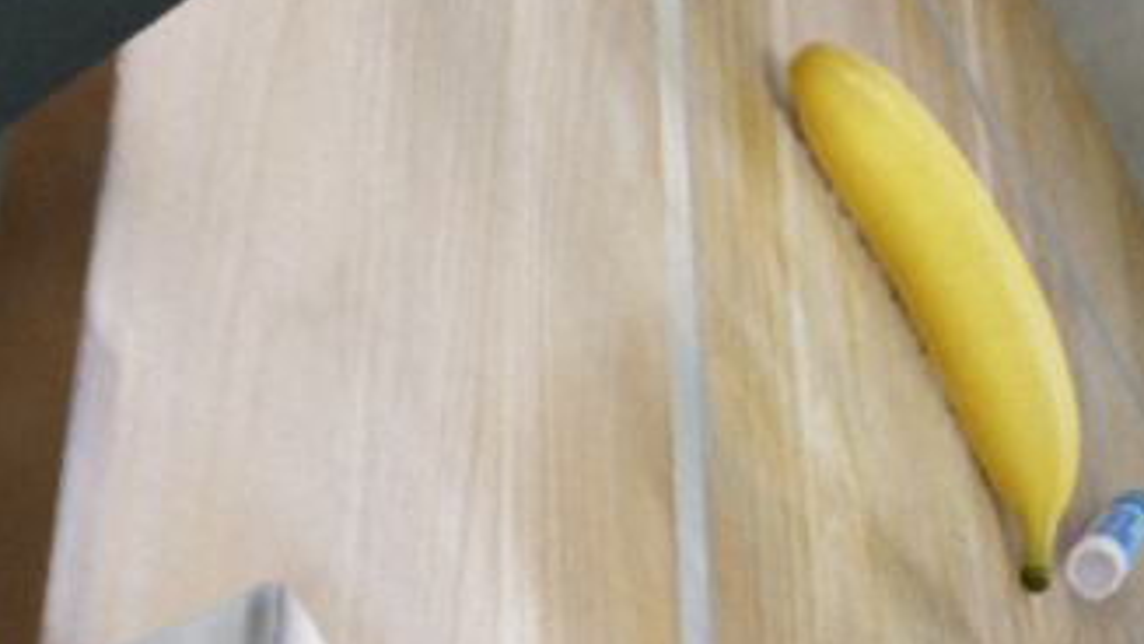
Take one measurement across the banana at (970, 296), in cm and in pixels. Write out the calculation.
Real size ≈ 3.7 cm
Edge pixels: (916, 322), (1028, 269)
Size in pixels = √((1028 − 916)² + (322 − 269)²) = 124 px
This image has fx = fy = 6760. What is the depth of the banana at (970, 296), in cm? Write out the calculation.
Depth = focal length × real size ÷ size in pixels = 6760 × 3.7 ÷ 124 = 201.7 cm
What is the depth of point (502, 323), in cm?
155.0
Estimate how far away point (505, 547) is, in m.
1.471
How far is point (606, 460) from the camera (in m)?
1.593
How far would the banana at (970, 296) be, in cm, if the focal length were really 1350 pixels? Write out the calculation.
Depth = focal length × real size ÷ size in pixels = 1350 × 3.7 ÷ 124 = 40.3 cm
